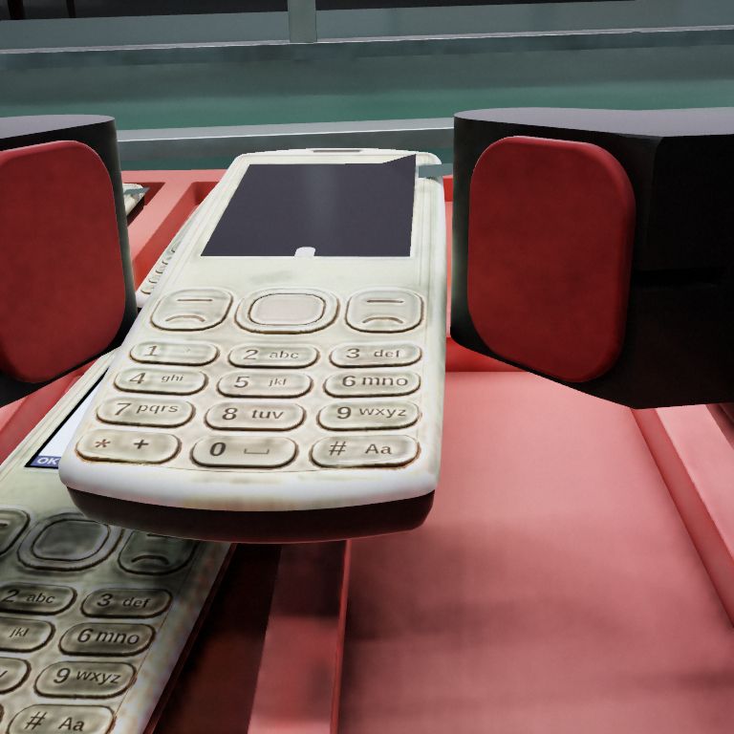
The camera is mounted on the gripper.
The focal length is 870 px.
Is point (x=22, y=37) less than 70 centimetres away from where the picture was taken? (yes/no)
No

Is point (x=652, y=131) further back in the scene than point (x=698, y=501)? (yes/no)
No

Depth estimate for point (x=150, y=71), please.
84.7 centimetres

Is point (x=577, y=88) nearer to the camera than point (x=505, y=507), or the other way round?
Point (x=505, y=507)

